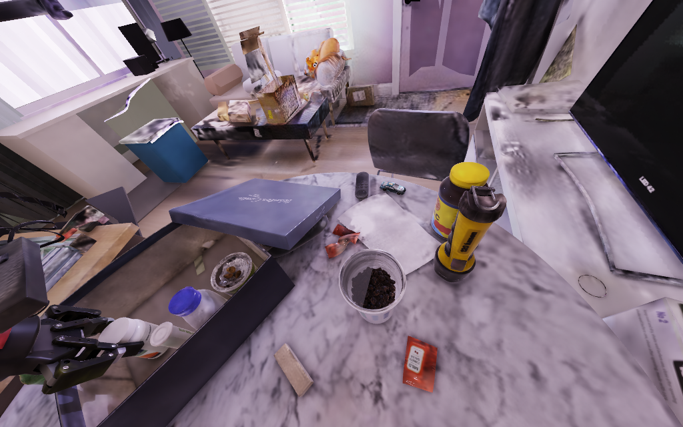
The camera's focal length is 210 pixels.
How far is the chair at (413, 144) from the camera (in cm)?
85.5
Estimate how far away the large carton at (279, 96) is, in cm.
181.0
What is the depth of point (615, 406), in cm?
26.6
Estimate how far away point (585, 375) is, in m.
0.288
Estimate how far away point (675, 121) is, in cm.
48.7
